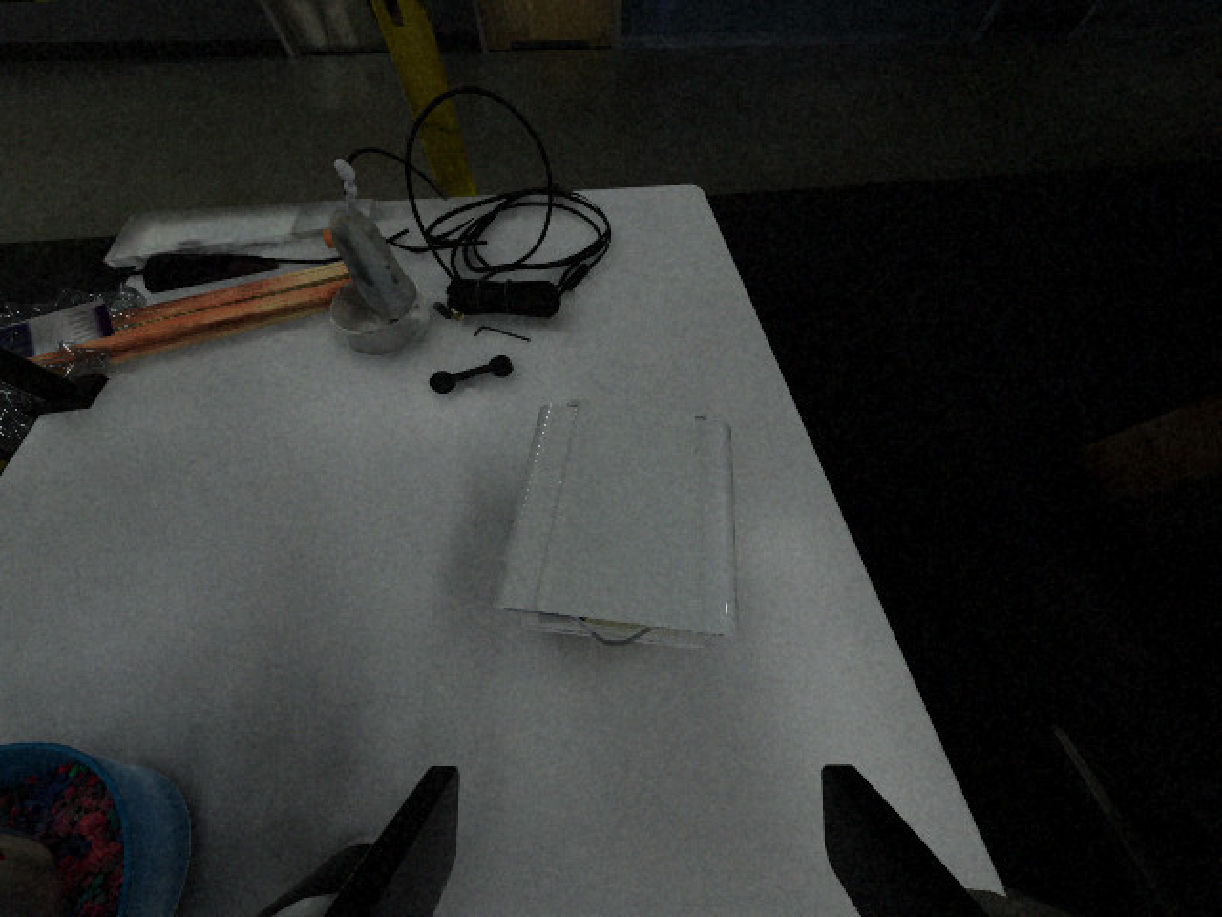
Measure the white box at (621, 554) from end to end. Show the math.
Physical span ~ 12.7 cm
Opposite edges: (613, 645), (636, 407)
Span in the image = sqrt((636 - 613)**2 + (645 - 407)**2) = 239 px
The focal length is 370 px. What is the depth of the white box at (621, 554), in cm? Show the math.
Depth = focal length * physical span / span in the image = 370 * 12.7 / 239 = 19.7 cm
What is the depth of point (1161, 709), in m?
0.942
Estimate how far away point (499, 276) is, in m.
0.472
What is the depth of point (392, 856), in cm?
6.3
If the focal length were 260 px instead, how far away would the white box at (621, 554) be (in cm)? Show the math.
Depth = focal length * physical span / span in the image = 260 * 12.7 / 239 = 13.8 cm
